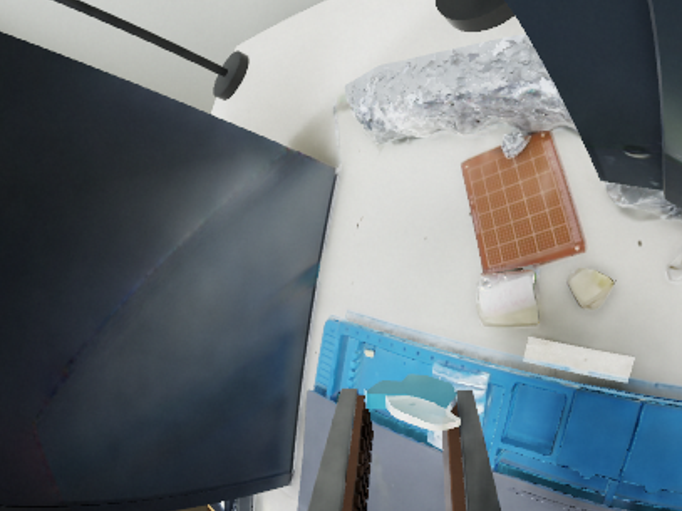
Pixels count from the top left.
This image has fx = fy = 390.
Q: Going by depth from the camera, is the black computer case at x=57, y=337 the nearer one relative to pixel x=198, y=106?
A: Yes
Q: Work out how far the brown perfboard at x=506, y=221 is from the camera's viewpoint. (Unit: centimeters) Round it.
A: 24 centimeters
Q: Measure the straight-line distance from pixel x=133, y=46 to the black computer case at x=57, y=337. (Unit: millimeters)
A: 870 millimeters
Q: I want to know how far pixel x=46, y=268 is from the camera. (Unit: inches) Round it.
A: 8 inches
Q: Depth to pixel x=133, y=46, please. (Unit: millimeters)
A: 787 millimeters
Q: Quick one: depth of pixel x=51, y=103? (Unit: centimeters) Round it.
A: 19 centimeters
